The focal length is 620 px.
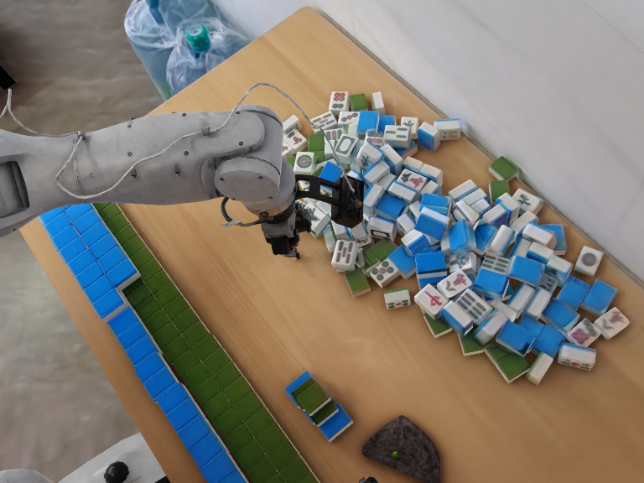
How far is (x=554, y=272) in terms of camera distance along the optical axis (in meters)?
0.886

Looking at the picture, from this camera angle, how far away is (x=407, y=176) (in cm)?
99.1

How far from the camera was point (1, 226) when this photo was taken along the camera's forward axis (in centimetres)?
68.8

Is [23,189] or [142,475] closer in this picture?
[23,189]

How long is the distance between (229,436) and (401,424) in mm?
241

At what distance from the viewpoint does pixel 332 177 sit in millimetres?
992

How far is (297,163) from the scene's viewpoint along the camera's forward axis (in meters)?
1.038

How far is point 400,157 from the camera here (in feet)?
3.276

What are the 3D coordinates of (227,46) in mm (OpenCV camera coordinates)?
(-261, -539, 1722)

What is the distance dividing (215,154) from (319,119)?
433 mm

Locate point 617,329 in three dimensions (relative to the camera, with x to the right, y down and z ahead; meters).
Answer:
(0.405, 0.120, 0.854)

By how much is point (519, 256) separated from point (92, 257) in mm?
669

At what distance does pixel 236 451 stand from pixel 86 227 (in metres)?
0.459

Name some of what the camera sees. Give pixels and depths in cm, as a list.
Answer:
- blue heap tile (466, 237): 89.2 cm
- blue backed mahjong tile (425, 268): 91.3 cm
- green row tile (281, 454): 85.5 cm
- white mahjong tile (585, 267): 90.0 cm
- blue row tile (217, 473): 85.5 cm

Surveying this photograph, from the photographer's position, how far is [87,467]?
1312mm

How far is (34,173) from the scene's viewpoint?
2.261ft

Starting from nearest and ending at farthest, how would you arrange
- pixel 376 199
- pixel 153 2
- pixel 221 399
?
1. pixel 221 399
2. pixel 376 199
3. pixel 153 2

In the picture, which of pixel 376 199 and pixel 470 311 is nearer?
pixel 470 311
